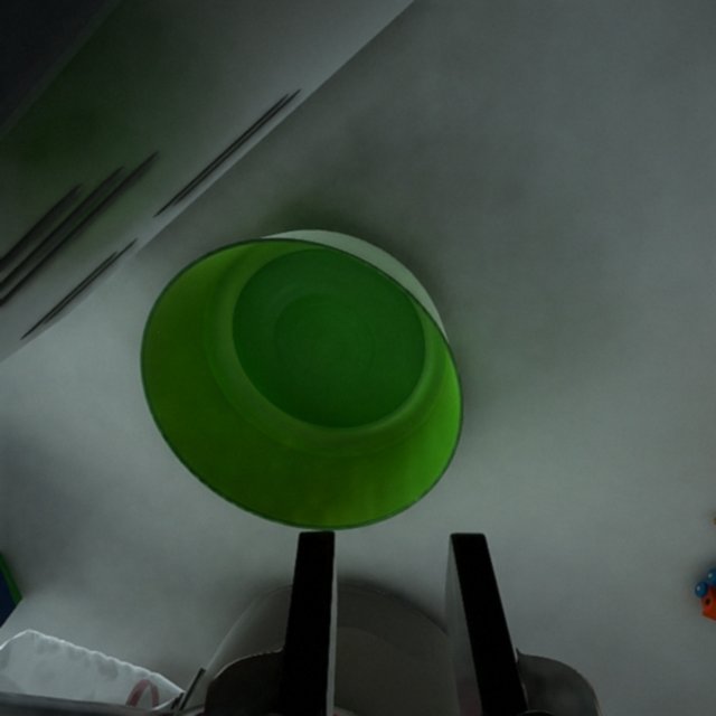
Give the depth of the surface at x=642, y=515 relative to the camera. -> 29.2 cm.
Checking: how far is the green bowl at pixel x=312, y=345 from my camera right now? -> 28.3 cm.
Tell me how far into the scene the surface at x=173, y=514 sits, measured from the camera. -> 34.9 cm.
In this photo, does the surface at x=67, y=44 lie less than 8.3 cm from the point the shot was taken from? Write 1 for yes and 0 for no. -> 1
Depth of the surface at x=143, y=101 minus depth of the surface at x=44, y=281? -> -6.8 cm.
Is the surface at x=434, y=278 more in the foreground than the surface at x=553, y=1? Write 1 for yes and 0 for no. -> 0
